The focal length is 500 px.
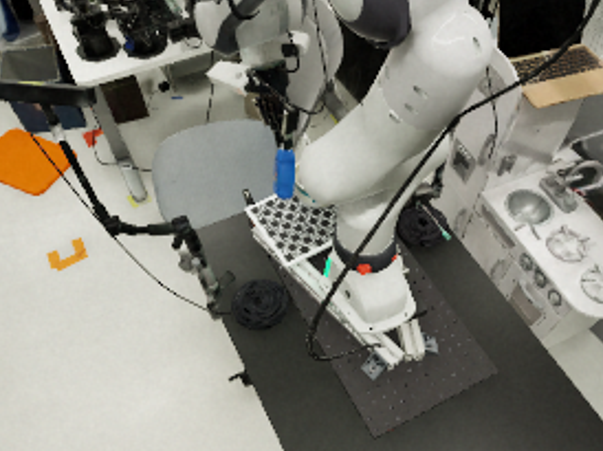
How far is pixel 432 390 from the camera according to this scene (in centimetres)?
97.4

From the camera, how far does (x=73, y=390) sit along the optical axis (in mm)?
1802

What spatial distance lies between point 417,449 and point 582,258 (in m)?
0.971

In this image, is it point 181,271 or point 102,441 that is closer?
point 102,441

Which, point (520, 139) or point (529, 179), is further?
point (529, 179)

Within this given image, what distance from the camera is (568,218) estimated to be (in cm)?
166.0

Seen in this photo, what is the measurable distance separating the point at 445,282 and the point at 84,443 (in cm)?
136.6

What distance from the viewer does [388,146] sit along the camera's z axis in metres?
0.687

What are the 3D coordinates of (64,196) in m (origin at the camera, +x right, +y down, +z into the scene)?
(-1.086, -0.111, 2.412)

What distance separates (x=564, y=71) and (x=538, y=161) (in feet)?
1.101

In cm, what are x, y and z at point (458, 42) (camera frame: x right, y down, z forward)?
(16.3, -18.1, 54.2)

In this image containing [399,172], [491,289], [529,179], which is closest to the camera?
[399,172]

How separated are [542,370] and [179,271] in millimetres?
1523

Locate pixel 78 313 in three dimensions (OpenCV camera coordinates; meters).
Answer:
(-0.891, 0.364, 2.011)

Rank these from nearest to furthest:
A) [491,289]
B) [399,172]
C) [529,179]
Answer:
[399,172] → [491,289] → [529,179]

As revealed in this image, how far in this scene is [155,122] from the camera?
2.726 metres

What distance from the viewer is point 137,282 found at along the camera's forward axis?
2.098 meters

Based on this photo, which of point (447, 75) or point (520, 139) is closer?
point (447, 75)

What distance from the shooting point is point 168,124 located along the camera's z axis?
271.3 centimetres

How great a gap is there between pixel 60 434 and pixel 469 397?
1450 millimetres

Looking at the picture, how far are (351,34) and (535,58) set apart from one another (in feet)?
3.967

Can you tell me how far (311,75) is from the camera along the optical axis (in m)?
1.486

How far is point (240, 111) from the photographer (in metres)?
2.767
